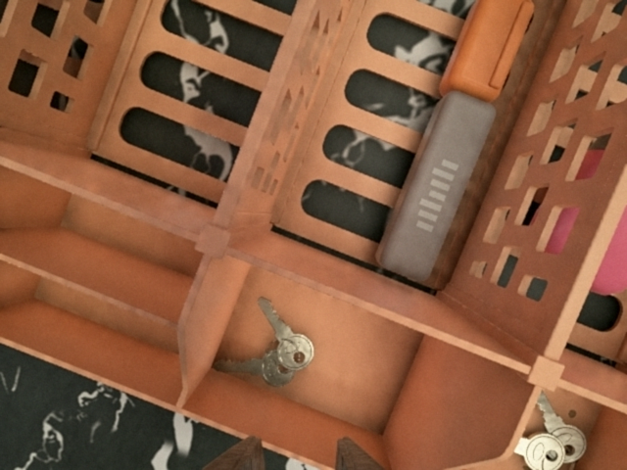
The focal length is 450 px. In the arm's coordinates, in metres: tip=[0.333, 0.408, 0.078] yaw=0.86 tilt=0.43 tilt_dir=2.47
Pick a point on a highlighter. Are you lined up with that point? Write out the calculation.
Highlighter: pixel (405, 241)
Where the gripper would land: (307, 330)
Gap right in the image ≈ 0.037 m
Gap up in the image ≈ 0.040 m
Image right, in the arm's axes = (cos(yaw), sin(yaw)) = (cos(0.86), sin(0.86)) = (0.652, 0.758)
Image up, in the arm's axes = (-sin(yaw), cos(yaw)) = (-0.758, 0.652)
Move = gap right × image right + gap up × image up = 0.037 × (0.652, 0.758) + 0.040 × (-0.758, 0.652) = (-0.006, 0.054) m
Goal = tip + move = (0.333, 0.408) + (-0.006, 0.054) = (0.327, 0.462) m
Length of the move = √((-0.006)² + 0.054²) = 0.054 m
Lined up (within 0.02 m)? 0.054 ≥ 0.02, so no
